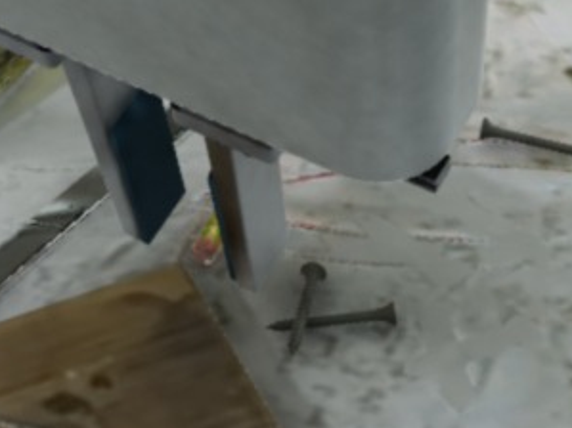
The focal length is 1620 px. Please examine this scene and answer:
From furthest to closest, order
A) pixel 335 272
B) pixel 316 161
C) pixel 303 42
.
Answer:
pixel 335 272
pixel 316 161
pixel 303 42

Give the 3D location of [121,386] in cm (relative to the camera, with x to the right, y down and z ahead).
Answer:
(-4.3, 4.6, 43.1)

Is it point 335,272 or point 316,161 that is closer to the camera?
point 316,161

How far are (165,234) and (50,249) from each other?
35 millimetres

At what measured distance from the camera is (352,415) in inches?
17.48

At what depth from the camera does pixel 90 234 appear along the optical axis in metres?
0.503

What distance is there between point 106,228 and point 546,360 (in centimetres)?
14.3

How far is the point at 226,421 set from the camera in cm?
42.0

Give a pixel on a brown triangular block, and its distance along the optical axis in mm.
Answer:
(154, 388), 430 mm

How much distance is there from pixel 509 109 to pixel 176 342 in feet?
0.530

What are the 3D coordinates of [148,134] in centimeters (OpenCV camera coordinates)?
(-3.6, -2.1, 43.2)

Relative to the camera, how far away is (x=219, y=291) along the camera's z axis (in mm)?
483

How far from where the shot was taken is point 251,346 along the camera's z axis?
1.526 feet

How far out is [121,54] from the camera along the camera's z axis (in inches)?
13.74

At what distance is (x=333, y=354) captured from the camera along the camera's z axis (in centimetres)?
46.2

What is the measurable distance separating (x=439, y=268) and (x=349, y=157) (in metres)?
0.159

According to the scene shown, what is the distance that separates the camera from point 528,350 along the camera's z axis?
460mm
